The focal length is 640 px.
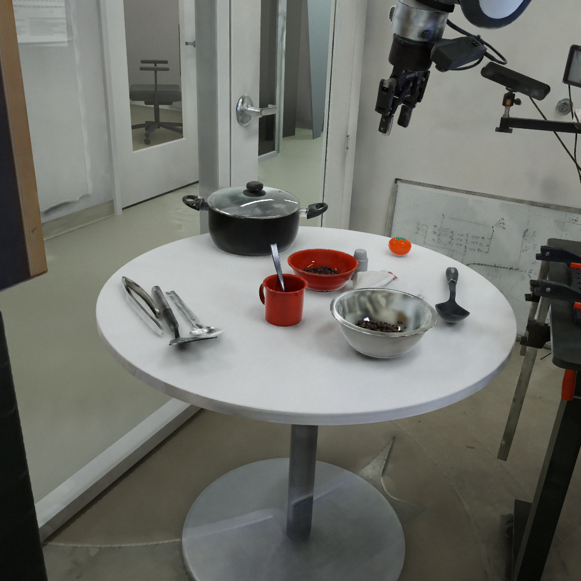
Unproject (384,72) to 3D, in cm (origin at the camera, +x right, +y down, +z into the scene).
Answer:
(40.3, -93.0, 273.2)

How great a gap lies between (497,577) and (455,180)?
1650 millimetres

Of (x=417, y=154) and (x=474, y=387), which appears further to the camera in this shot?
(x=417, y=154)

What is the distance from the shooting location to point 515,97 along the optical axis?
2.517m

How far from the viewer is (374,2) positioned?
2649 millimetres

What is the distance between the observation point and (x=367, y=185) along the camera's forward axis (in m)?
2.957

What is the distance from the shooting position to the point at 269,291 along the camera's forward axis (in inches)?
50.09

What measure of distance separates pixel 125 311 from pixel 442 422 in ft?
4.336

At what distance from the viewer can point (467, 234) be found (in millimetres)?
2789

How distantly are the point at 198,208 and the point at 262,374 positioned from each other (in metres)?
0.668

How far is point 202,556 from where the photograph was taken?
164.5 cm

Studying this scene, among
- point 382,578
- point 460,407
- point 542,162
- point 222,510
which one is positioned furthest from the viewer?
point 542,162

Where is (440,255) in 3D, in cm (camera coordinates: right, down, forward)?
(39.5, -9.4, 169.0)

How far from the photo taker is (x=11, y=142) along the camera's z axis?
88.7 centimetres

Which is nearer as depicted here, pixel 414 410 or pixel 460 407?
pixel 414 410

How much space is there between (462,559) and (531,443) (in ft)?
1.995

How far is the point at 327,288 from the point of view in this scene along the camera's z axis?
1.431 meters
